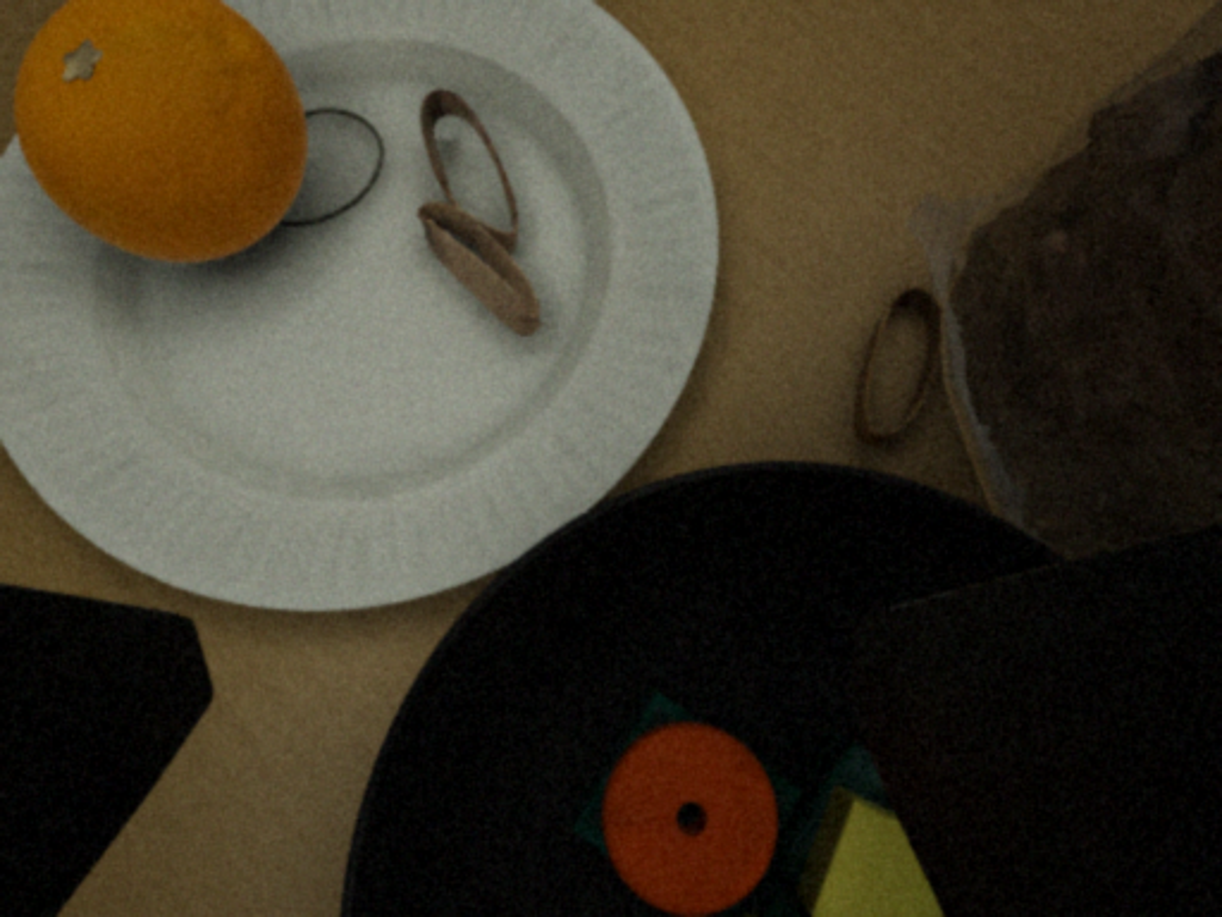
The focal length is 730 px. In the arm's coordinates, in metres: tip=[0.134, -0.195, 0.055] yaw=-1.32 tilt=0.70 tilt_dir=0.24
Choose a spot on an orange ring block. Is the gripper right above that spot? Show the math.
Orange ring block: at (698, 884)
Where the gripper would land: (572, 656)
Gap right in the image ≈ 0.028 m
Gap up in the image ≈ -0.046 m
Image right, in the arm's axes = (cos(yaw), sin(yaw)) = (cos(-1.32), sin(-1.32)) = (0.248, -0.969)
Image up, in the arm's axes = (-sin(yaw), cos(yaw)) = (0.969, 0.248)
Move = gap right * image right + gap up * image up = 0.028 * (0.248, -0.969) + (-0.046) * (0.969, 0.248) = (-0.038, -0.039) m
Target = tip + move = (0.134, -0.195) + (-0.038, -0.039) = (0.096, -0.234) m
Distance to move = sqrt((-0.038)^2 + (-0.039)^2) = 0.054 m
Lined up (within 0.02 m)? 0.054 >= 0.02, so no
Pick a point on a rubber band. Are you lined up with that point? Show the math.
Rubber band: at (867, 438)
Where the gripper would land: (572, 656)
Gap right in the image ≈ 0.088 m
Gap up in the image ≈ 0.064 m
Image right, in the arm's axes = (cos(yaw), sin(yaw)) = (cos(-1.32), sin(-1.32)) = (0.248, -0.969)
Image up, in the arm's axes = (-sin(yaw), cos(yaw)) = (0.969, 0.248)
Move = gap right * image right + gap up * image up = 0.088 * (0.248, -0.969) + 0.064 * (0.969, 0.248) = (0.084, -0.069) m
Target = tip + move = (0.134, -0.195) + (0.084, -0.069) = (0.218, -0.264) m
Distance to move = sqrt(0.084^2 + (-0.069)^2) = 0.109 m
Lined up (within 0.02 m)? 0.109 >= 0.02, so no
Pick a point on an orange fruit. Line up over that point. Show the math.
Orange fruit: at (113, 91)
Where the gripper would land: (572, 656)
Gap right in the image ≈ -0.115 m
Gap up in the image ≈ 0.137 m
Image right, in the arm's axes = (cos(yaw), sin(yaw)) = (cos(-1.32), sin(-1.32)) = (0.248, -0.969)
Image up, in the arm's axes = (-sin(yaw), cos(yaw)) = (0.969, 0.248)
Move = gap right * image right + gap up * image up = -0.115 * (0.248, -0.969) + 0.137 * (0.969, 0.248) = (0.104, 0.145) m
Target = tip + move = (0.134, -0.195) + (0.104, 0.145) = (0.238, -0.050) m
Distance to move = sqrt(0.104^2 + 0.145^2) = 0.178 m
Lined up to begin with (within 0.02 m)? 0.178 >= 0.02, so no
